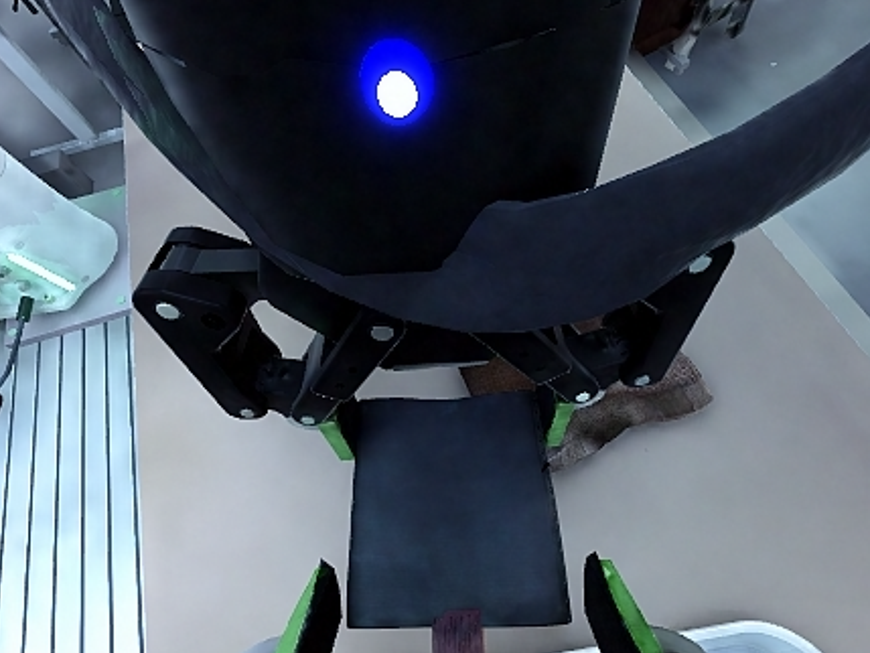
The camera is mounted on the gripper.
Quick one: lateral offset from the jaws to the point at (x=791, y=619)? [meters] The lateral shift required before the jaws line up with the point at (x=791, y=619) is 0.225 m to the right.
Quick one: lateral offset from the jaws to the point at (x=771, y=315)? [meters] The lateral shift required before the jaws line up with the point at (x=771, y=315) is 0.278 m to the right.
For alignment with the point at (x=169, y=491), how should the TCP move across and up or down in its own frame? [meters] The sideways and vertical offset from the gripper's axis to the point at (x=169, y=491) is 0.228 m to the left and 0.067 m down.
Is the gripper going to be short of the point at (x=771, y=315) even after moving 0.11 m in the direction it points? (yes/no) yes
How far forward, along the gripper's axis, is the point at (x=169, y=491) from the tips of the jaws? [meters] The approach-axis offset between the TCP and the point at (x=169, y=491) is 0.159 m.
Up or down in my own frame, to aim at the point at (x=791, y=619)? For the fingers to point right at the point at (x=791, y=619), the wrist-cam view says move down.
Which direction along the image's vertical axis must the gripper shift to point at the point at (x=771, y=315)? From the wrist cam's viewpoint, getting the tool on the point at (x=771, y=315) means going up.
